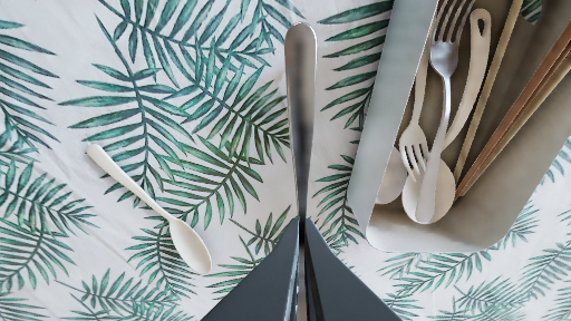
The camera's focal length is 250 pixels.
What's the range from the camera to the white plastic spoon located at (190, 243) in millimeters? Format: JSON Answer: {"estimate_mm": 255}
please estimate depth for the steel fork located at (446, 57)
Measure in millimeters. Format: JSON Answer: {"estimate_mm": 187}
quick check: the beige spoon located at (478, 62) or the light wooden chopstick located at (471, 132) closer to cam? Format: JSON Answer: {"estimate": "beige spoon"}
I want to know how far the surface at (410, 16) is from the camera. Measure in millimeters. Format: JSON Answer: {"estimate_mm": 150}
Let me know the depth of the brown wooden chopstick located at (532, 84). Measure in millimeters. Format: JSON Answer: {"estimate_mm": 164}
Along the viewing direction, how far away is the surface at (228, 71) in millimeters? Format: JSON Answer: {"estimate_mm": 190}
